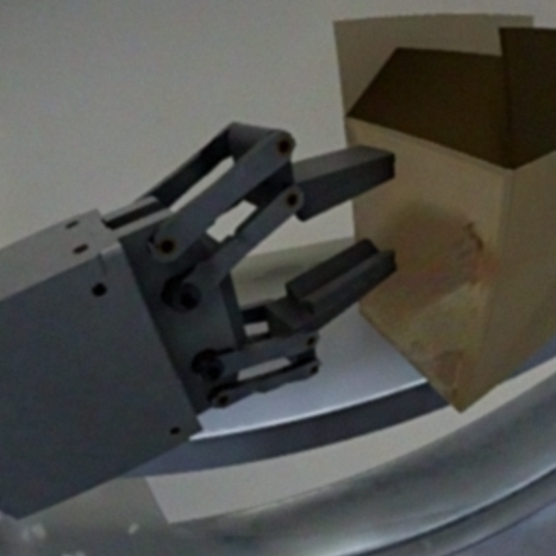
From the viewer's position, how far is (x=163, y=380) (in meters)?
0.125

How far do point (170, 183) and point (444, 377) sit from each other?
16.5 centimetres

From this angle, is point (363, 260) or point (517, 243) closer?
point (517, 243)

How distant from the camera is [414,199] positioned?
161 mm

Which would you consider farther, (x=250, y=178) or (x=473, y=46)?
(x=473, y=46)

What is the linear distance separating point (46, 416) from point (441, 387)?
0.188 meters

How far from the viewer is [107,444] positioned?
0.123 metres

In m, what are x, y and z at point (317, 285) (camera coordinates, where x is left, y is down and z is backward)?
(-0.019, 0.004, -0.184)

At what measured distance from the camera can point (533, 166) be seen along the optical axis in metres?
0.110

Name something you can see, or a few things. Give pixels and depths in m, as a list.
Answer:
- brown cardboard box (473, 102): 0.126 m

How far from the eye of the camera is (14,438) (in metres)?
0.099

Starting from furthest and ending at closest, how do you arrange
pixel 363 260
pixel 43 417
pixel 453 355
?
1. pixel 363 260
2. pixel 453 355
3. pixel 43 417

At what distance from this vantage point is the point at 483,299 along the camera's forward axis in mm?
142

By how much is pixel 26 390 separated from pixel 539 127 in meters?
0.187

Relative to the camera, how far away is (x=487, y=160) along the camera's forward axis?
11.5 centimetres

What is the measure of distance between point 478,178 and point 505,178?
0.013 m

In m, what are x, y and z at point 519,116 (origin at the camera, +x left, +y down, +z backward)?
(-0.078, -0.049, -0.099)

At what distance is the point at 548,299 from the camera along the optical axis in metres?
0.171
